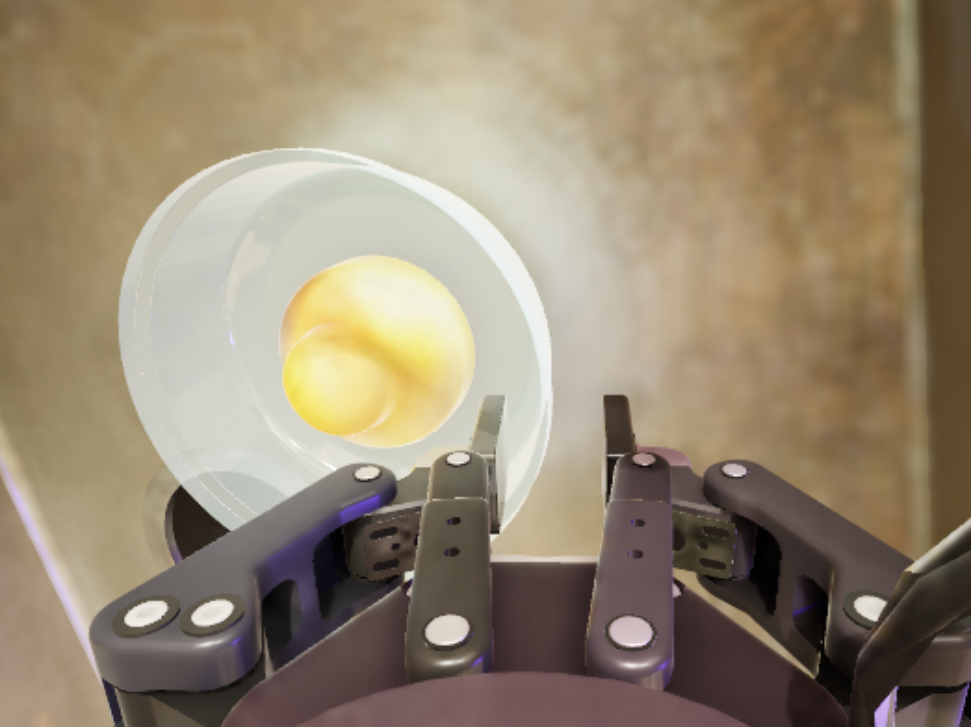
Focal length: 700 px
What is the projected distance from the fingertips to point column 942, row 158 along the approach direction?
0.010 metres.
How far does the TCP still need to travel forward to reach the level of point column 593, row 433?
(A) 0.058 metres
(B) 0.113 metres
A
Homework: in the wrist camera image, how far above or below the gripper axis is point column 942, row 158?
(A) 0.072 metres up
(B) 0.072 metres down
A
